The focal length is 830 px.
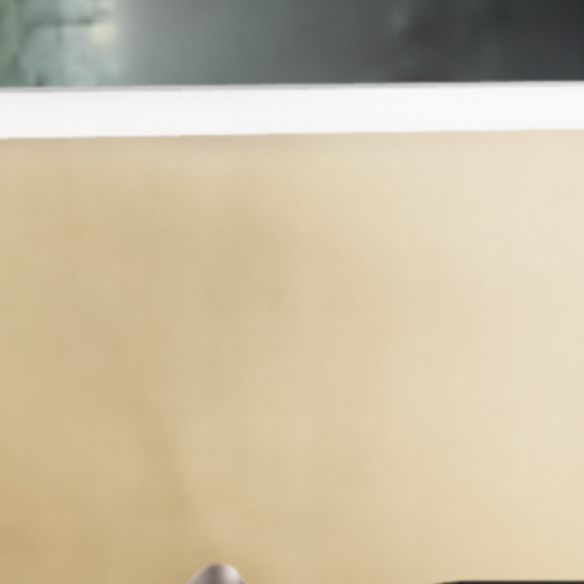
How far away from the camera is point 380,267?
10.7 cm

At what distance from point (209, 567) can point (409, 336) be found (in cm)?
4.0

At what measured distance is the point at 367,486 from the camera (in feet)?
0.358

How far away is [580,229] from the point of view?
108 millimetres

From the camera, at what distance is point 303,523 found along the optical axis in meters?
0.109

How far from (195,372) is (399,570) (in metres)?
0.038

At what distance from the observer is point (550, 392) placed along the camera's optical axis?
4.29 inches

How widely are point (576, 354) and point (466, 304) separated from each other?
0.015 meters

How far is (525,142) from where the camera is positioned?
107mm

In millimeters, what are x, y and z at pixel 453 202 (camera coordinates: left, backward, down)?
(-20, -107, -11)

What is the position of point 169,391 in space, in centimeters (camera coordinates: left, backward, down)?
(1.6, -10.7, 1.3)

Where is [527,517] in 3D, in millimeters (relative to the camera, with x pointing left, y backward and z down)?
(-31, -110, 29)

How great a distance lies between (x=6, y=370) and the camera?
0.106 m

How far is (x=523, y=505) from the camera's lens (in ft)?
0.360

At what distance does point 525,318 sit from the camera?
0.108 m
